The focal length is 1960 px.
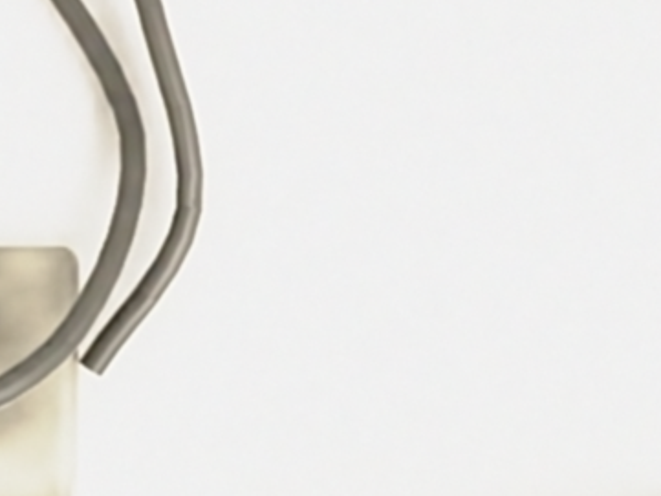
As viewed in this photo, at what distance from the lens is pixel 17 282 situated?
0.995 feet

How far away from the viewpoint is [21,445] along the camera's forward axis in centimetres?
30.0

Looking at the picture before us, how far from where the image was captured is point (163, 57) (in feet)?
0.977

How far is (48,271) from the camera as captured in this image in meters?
0.304

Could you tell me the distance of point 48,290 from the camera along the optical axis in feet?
0.995

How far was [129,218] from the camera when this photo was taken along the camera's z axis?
0.298 m

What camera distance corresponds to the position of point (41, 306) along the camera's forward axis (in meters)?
0.303
